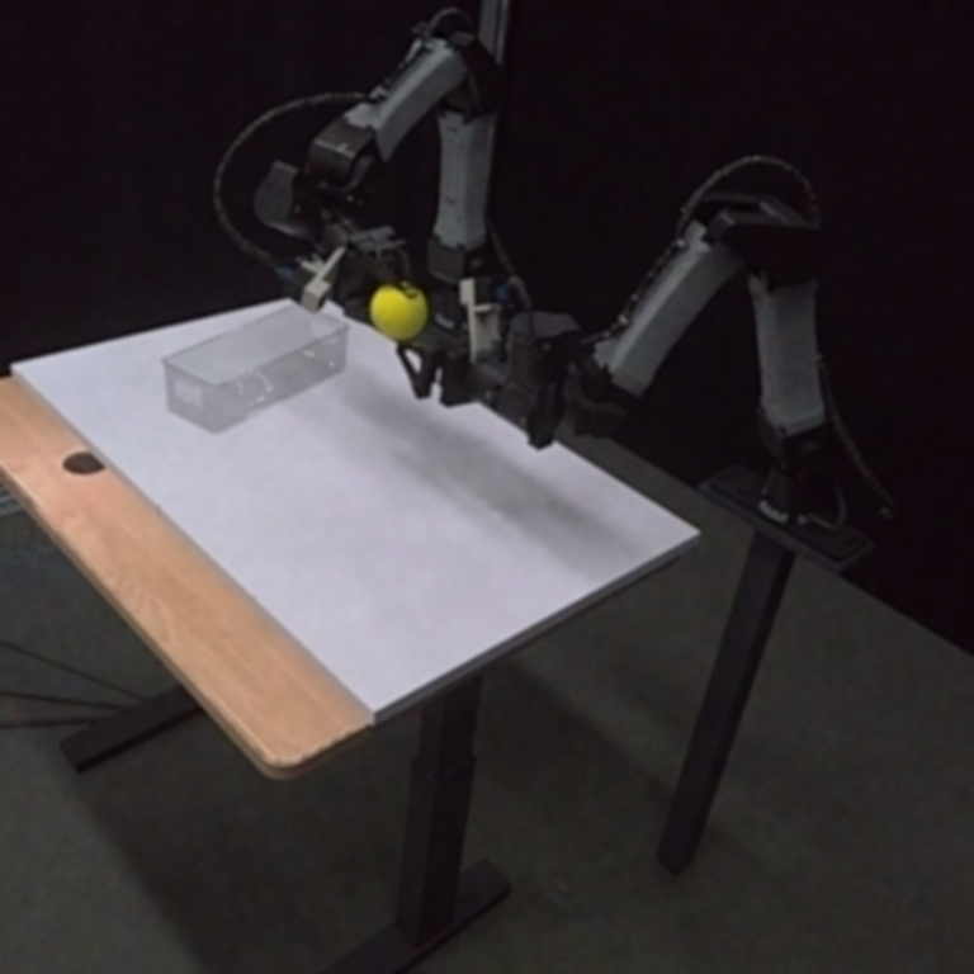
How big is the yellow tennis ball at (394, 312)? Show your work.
True span ≈ 6.5 cm
Edges: (371, 308), (426, 318)
Span in the image = √((426 - 371)² + (318 - 308)²) = 56 px
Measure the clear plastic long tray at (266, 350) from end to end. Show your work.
True span ≈ 27.0 cm
Edges: (167, 411), (347, 337)
Span in the image = √((347 - 167)² + (411 - 337)²) = 195 px
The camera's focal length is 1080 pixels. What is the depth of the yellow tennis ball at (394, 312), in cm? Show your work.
Distance = focal length · true span / span in the image = 1080 · 6.5 / 56 = 125.4 cm
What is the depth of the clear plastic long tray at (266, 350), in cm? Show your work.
Distance = focal length · true span / span in the image = 1080 · 27.0 / 195 = 149.5 cm
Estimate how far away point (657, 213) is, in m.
2.477
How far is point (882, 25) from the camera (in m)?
1.966
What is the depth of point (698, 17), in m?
2.240
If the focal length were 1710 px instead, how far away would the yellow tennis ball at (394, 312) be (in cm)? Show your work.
Distance = focal length · true span / span in the image = 1710 · 6.5 / 56 = 198.5 cm
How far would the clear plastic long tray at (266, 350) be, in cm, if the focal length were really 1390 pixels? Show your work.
Distance = focal length · true span / span in the image = 1390 · 27.0 / 195 = 192.5 cm
